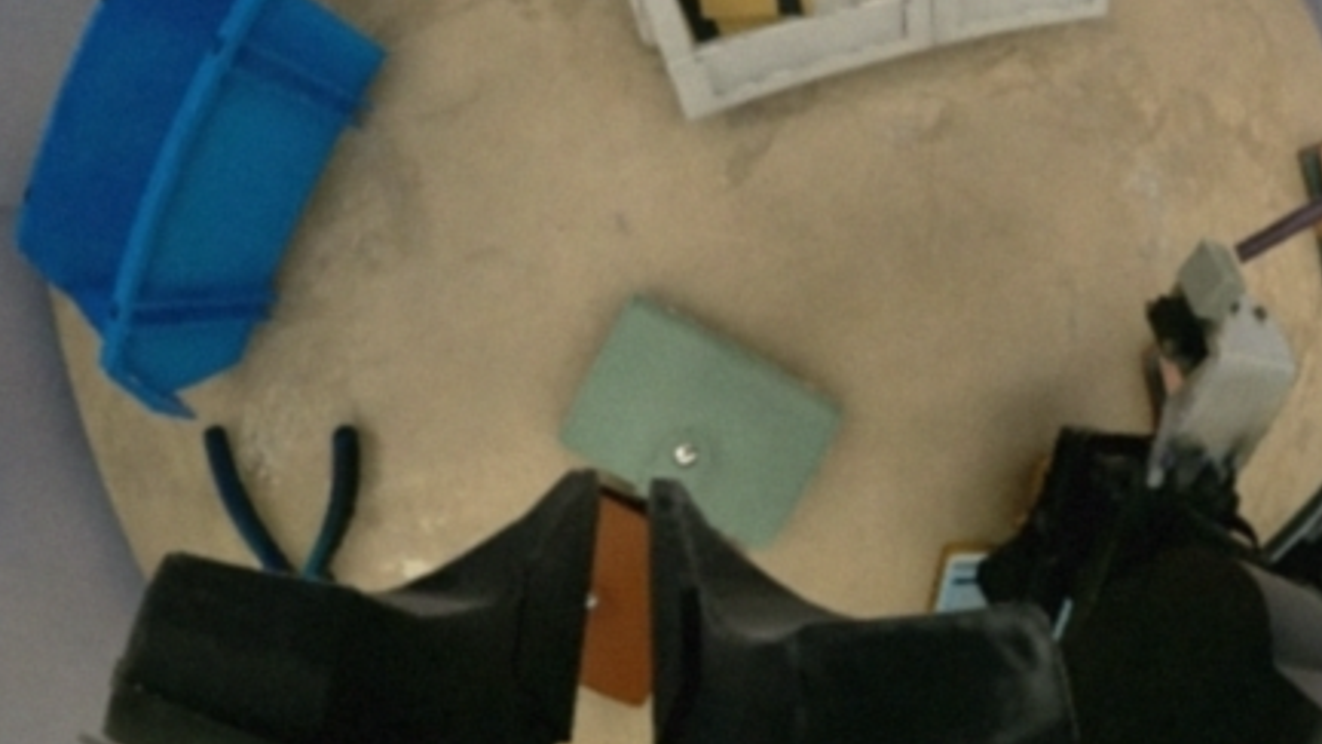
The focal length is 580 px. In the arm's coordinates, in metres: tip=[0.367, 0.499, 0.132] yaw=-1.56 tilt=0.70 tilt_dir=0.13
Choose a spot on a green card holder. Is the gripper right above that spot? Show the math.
Green card holder: pixel (766, 460)
Spot straight below the gripper: (657, 403)
Offset right in the image ≈ 0.048 m
Offset up in the image ≈ -0.023 m
Image right, in the arm's axes = (cos(yaw), sin(yaw)) = (cos(-1.56), sin(-1.56)) = (0.011, -1.000)
Image up, in the arm's axes = (-sin(yaw), cos(yaw)) = (1.000, 0.011)
Move = offset right * image right + offset up * image up = 0.048 * (0.011, -1.000) + (-0.023) * (1.000, 0.011) = (-0.022, -0.048) m
New position = tip + move = (0.367, 0.499) + (-0.022, -0.048) = (0.345, 0.451) m
Distance to move = sqrt((-0.022)^2 + (-0.048)^2) = 0.053 m
Lined up (within 0.02 m)? 0.053 >= 0.02, so no
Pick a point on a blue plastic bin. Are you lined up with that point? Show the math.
Blue plastic bin: pixel (172, 274)
Spot straight below the gripper: (657, 403)
Offset right in the image ≈ -0.223 m
Offset up in the image ≈ 0.060 m
Image right, in the arm's axes = (cos(yaw), sin(yaw)) = (cos(-1.56), sin(-1.56)) = (0.011, -1.000)
Image up, in the arm's axes = (-sin(yaw), cos(yaw)) = (1.000, 0.011)
Move = offset right * image right + offset up * image up = -0.223 * (0.011, -1.000) + 0.060 * (1.000, 0.011) = (0.058, 0.224) m
New position = tip + move = (0.367, 0.499) + (0.058, 0.224) = (0.425, 0.723) m
Distance to move = sqrt(0.058^2 + 0.224^2) = 0.231 m
Lined up (within 0.02 m)? 0.231 >= 0.02, so no
